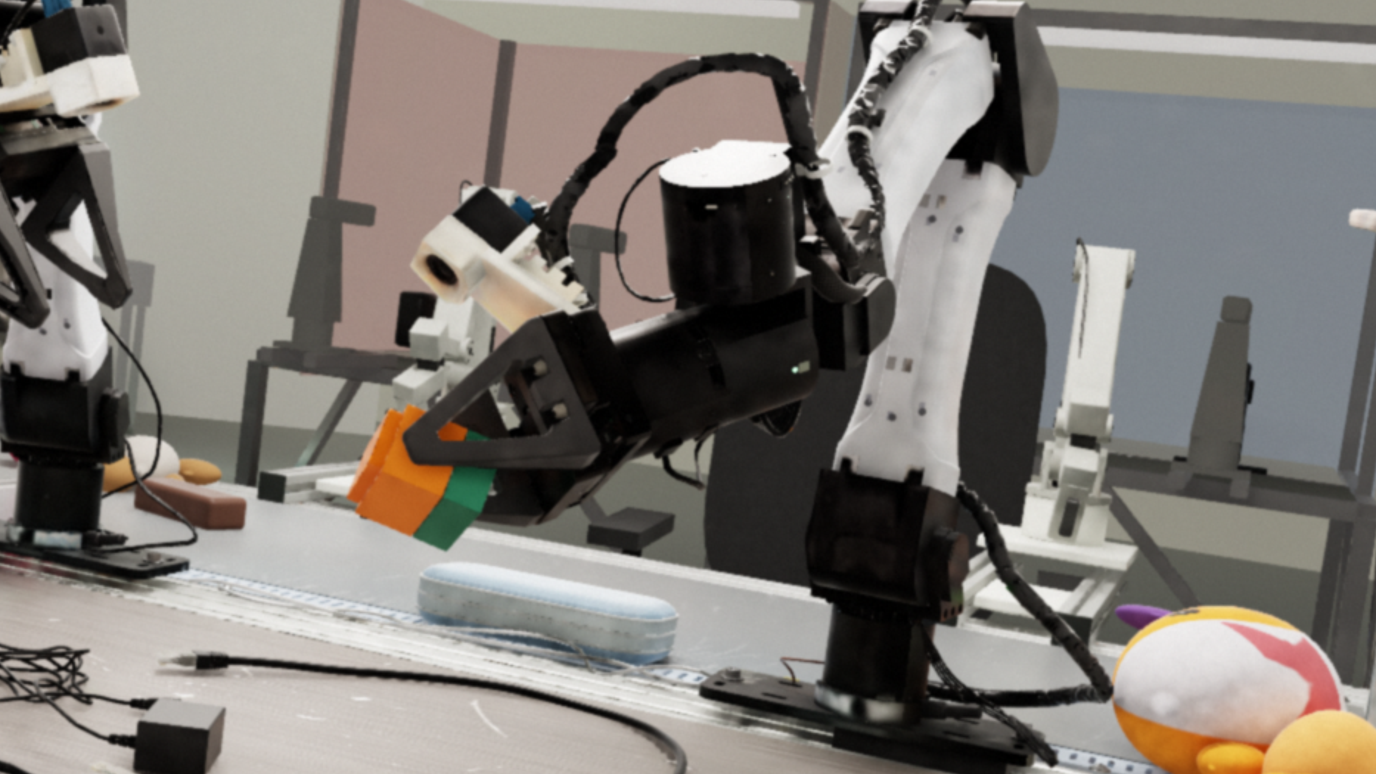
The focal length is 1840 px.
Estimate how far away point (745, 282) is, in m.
0.832
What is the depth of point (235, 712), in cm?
101.6
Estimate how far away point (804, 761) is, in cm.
105.2
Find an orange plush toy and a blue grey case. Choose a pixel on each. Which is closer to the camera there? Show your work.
Orange plush toy: pixel (1286, 715), depth ≈ 103.9 cm
Blue grey case: pixel (531, 599), depth ≈ 125.9 cm
Compare the depths: 103.9 < 125.9
Answer: orange plush toy
